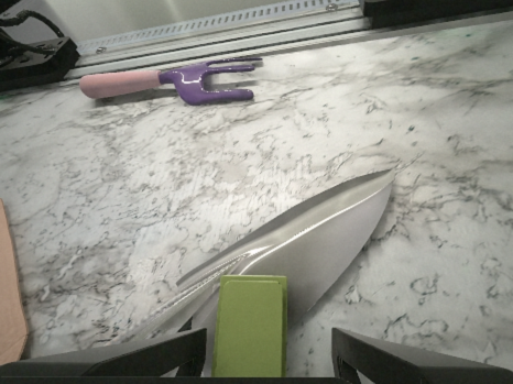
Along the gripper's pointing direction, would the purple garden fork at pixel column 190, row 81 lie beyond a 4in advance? Yes
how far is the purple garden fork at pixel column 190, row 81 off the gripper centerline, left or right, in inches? Left by 3.6in
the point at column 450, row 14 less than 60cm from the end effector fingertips Yes
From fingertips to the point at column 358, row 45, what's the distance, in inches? 11.3in
